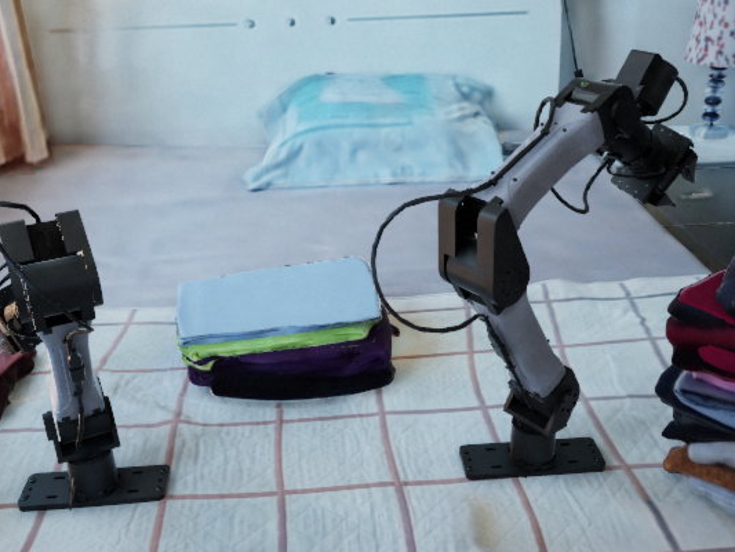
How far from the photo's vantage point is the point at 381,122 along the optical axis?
93.15 inches

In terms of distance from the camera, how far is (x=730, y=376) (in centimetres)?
99.4

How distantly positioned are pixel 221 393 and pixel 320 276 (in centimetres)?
31.0

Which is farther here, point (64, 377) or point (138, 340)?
point (138, 340)

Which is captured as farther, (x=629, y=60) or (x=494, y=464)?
(x=494, y=464)

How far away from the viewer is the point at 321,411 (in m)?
1.327

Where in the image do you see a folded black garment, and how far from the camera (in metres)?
(679, 427), 1.116 metres

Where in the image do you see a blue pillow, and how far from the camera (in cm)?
[377, 109], 240.2 cm

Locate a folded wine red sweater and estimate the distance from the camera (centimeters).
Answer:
(734, 347), 98.5 centimeters

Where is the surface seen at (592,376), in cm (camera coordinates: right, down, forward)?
(37.9, 16.8, 140.0)

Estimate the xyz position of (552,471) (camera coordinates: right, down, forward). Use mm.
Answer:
(259, 273, 1164)

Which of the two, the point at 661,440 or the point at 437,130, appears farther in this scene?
the point at 437,130

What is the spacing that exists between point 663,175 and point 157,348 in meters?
0.921

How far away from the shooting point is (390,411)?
131.5cm

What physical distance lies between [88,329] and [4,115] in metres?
1.707

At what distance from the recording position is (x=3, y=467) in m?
1.216

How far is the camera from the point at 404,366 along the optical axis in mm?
1447

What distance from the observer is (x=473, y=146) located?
93.52 inches

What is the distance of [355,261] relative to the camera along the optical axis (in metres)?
1.609

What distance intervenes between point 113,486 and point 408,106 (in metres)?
1.607
